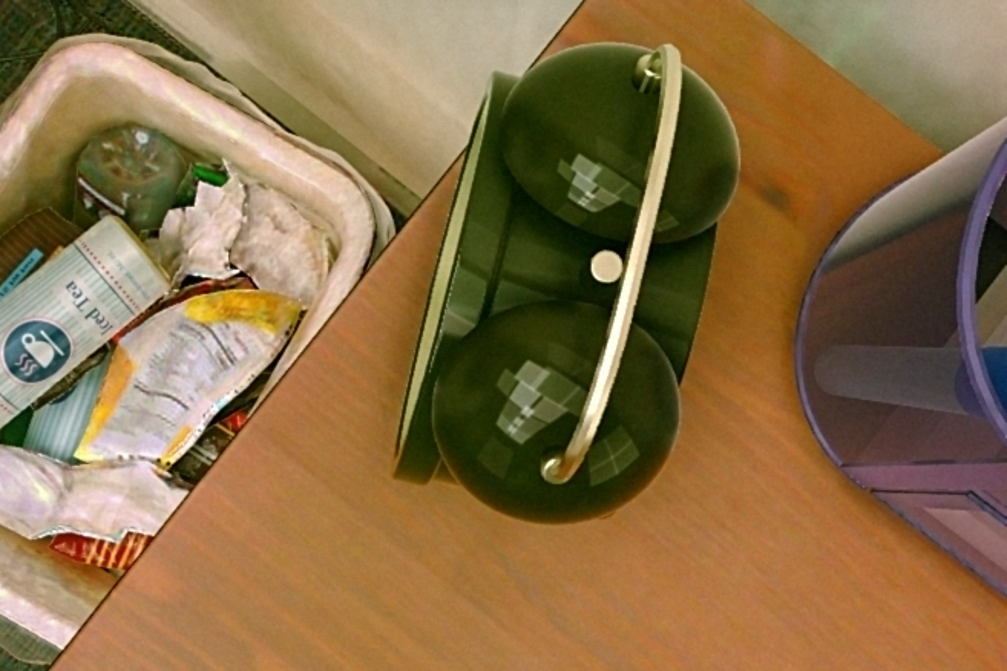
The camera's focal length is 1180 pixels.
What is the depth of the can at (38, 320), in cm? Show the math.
Real size ≈ 5.5 cm
Edge pixels: (12, 289), (75, 365)
Size in the image = √((75 - 12)² + (365 - 289)²) = 99 px
Distance from the camera = focal length × real size / size in the image = 1180 × 5.5 / 99 = 65.6 cm
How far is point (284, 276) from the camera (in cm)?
75.1
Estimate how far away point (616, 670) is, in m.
0.325
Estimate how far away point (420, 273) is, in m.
0.329
